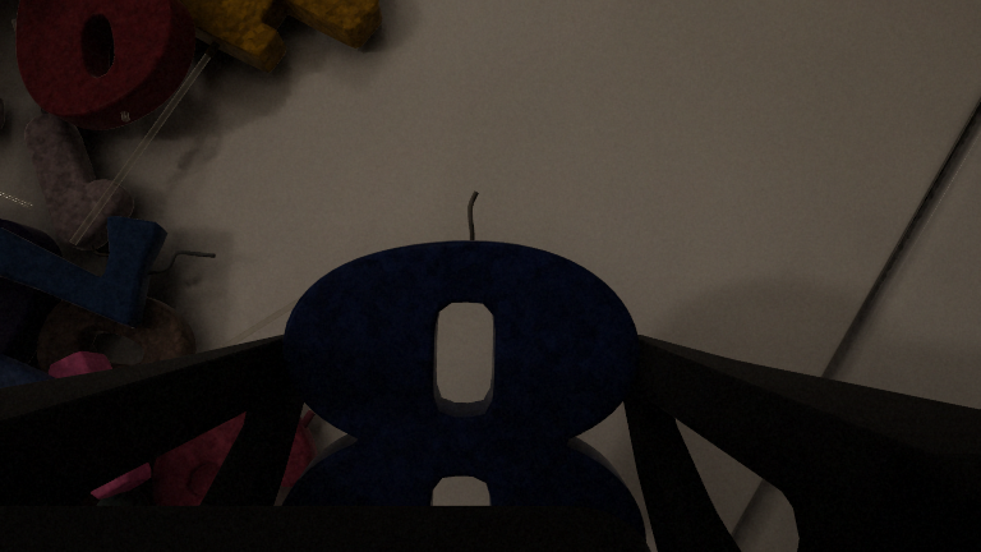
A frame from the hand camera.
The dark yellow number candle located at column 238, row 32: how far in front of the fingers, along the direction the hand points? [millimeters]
Around 105 mm to go.
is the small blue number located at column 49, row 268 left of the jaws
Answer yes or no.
Yes.
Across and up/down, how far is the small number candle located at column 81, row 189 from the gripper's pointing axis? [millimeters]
Go 125 mm left and 16 mm up.
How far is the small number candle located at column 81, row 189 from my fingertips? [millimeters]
About 150 mm.
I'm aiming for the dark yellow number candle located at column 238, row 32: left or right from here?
Easy: left.
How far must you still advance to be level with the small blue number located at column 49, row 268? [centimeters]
Estimated 5.4 cm.
